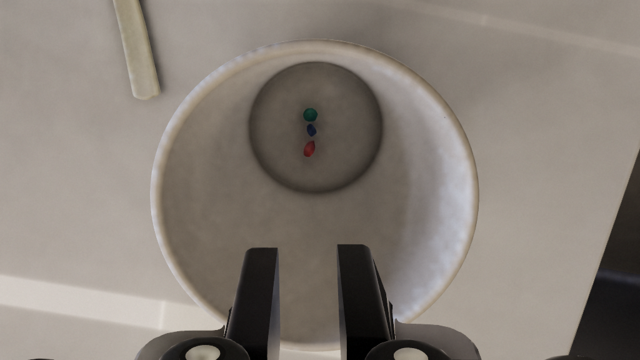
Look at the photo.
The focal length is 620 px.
* **estimated depth of the point at (592, 140):** 27.9 cm
* **the point at (440, 208) observed depth:** 18.7 cm
* **the knife seen at (142, 88) camera distance:** 26.7 cm
* **camera range to the point at (321, 0):** 26.1 cm
* **depth at the point at (605, 109):** 27.5 cm
* **spatial distance the knife seen at (142, 88) to the point at (140, 130):** 2.0 cm
